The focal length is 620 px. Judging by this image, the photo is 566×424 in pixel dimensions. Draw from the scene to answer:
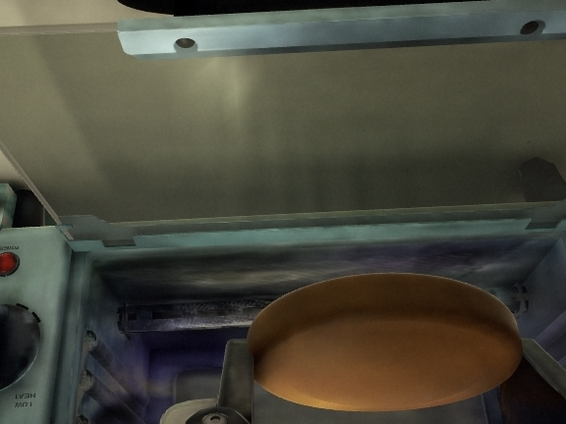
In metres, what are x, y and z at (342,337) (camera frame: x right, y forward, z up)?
(0.013, 0.138, -0.028)

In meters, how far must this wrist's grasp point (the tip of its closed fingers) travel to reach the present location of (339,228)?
0.123

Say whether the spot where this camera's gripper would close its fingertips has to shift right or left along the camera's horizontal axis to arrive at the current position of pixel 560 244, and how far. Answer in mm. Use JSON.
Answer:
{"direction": "right", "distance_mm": 119}

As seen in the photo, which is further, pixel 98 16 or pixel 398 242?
pixel 398 242

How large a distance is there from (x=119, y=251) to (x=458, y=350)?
204mm

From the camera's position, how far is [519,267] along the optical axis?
352 mm

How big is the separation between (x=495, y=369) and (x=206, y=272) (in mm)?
207

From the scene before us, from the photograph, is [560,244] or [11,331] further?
[560,244]

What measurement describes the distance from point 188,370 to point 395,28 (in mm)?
320

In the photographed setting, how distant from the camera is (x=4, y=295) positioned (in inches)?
11.16

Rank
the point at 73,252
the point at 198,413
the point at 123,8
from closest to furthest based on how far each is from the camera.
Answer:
the point at 198,413
the point at 123,8
the point at 73,252

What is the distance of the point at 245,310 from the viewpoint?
0.369m

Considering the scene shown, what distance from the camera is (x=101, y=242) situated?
0.291m

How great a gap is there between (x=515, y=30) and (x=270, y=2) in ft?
0.231

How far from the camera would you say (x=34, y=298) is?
28.2 cm

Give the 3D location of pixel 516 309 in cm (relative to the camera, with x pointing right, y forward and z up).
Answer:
(13.8, 36.8, -5.8)

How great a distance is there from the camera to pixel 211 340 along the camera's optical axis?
0.438m

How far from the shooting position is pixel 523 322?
0.376m

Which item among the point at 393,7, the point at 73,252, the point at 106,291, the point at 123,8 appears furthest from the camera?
the point at 106,291

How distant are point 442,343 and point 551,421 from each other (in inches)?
1.13

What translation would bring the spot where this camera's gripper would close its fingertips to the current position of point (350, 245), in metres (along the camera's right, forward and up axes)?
(0.009, 0.143, 0.024)

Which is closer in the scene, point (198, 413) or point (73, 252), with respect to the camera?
point (198, 413)

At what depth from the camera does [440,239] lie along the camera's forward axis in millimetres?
311

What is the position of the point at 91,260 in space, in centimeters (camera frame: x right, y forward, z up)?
(-9.5, 30.9, -2.4)

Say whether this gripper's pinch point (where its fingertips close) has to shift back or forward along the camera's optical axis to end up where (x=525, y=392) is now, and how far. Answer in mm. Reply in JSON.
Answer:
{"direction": "back", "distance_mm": 20}

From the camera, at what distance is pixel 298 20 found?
0.557 ft

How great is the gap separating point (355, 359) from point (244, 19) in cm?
9.5
